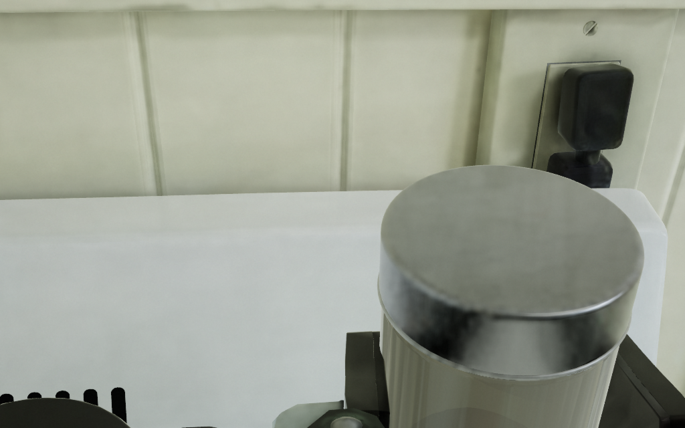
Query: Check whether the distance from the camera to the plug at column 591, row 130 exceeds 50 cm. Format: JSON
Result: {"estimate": false}
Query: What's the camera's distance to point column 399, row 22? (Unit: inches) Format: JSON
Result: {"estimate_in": 13.3}
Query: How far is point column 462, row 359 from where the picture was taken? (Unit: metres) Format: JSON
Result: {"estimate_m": 0.128}
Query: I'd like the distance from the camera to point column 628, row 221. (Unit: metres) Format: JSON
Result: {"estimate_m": 0.140}
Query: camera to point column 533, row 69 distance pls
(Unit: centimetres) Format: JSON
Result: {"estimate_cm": 34.7}
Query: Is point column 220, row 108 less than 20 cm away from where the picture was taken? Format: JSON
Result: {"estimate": false}
